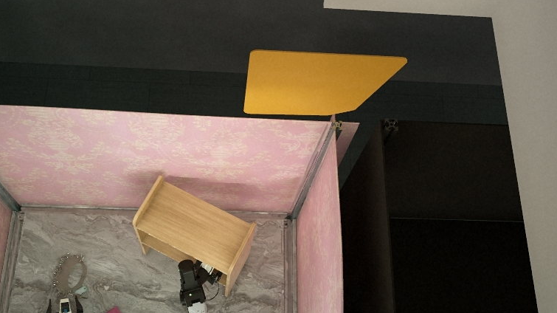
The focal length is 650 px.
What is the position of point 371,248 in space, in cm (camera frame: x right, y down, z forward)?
(29.7, 29.3, 208.5)

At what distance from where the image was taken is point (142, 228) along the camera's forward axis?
92.06 inches

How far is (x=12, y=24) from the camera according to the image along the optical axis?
347.7cm

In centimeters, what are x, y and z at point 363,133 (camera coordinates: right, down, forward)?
(50.9, -14.0, 389.3)

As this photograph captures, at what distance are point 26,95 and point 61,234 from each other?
4.498ft

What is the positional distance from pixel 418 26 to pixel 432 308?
1.537 metres

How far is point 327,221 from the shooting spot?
2095mm

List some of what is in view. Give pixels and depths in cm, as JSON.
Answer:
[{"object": "wooden shelf", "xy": [218, 246], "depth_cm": 234.1}, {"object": "brown keyring", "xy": [66, 270], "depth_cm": 266.5}]

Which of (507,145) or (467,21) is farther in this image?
(467,21)

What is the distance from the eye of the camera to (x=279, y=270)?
2758 millimetres

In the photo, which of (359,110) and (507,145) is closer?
(507,145)

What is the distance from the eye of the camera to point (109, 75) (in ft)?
12.703

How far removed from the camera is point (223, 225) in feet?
7.785

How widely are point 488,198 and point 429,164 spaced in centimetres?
50.2

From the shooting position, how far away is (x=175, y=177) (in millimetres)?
2469

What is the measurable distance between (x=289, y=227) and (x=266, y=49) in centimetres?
125.8

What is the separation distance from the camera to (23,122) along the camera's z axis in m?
2.024

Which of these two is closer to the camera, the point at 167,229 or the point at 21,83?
the point at 167,229
